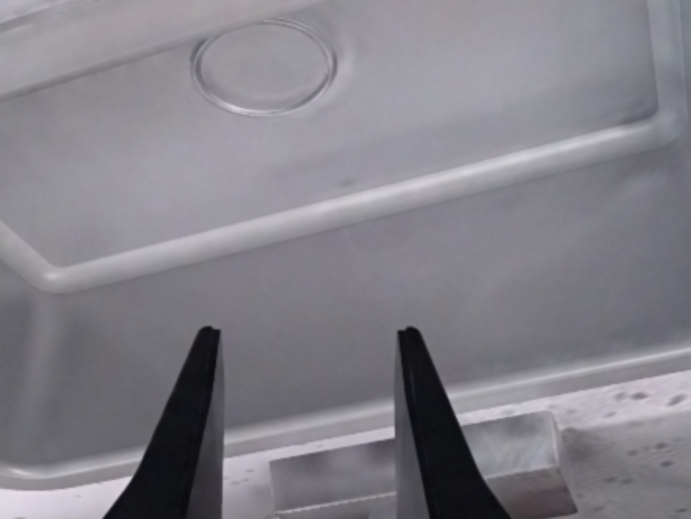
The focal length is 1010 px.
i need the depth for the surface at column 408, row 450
About 126 millimeters
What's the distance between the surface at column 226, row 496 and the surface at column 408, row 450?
About 245 millimeters
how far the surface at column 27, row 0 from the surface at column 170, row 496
About 87 millimeters
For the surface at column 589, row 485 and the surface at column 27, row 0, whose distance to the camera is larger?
The surface at column 589, row 485
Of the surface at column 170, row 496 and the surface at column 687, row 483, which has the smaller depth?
The surface at column 170, row 496
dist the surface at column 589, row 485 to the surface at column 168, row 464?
About 286 millimeters
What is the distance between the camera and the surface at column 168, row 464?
About 115 millimeters
